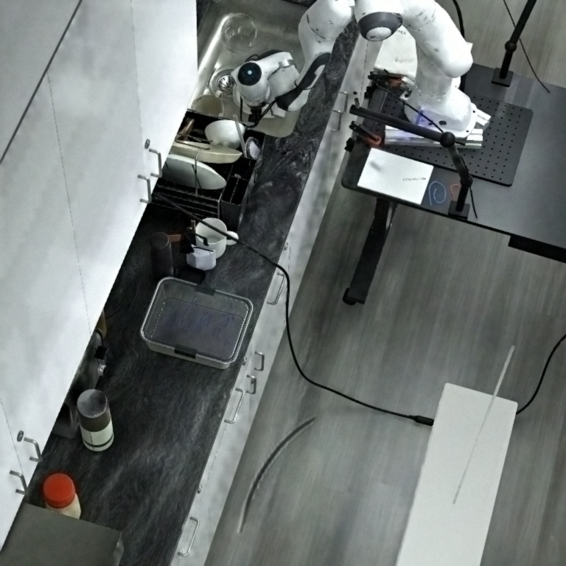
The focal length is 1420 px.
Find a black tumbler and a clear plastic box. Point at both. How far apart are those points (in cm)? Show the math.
Black tumbler: pixel (166, 268), depth ≈ 390.1 cm
Clear plastic box: pixel (214, 334), depth ≈ 379.6 cm
Difference across the image ≈ 22.5 cm
Depth difference = 390.1 - 379.6 = 10.5 cm
Total distance = √(difference across the image² + depth difference²) = √(22.5² + 10.5²) = 24.8 cm
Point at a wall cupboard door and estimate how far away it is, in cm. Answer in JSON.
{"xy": [158, 34], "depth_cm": 320.5}
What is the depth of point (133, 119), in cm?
319.3
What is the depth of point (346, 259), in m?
5.040
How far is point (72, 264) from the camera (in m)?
3.018
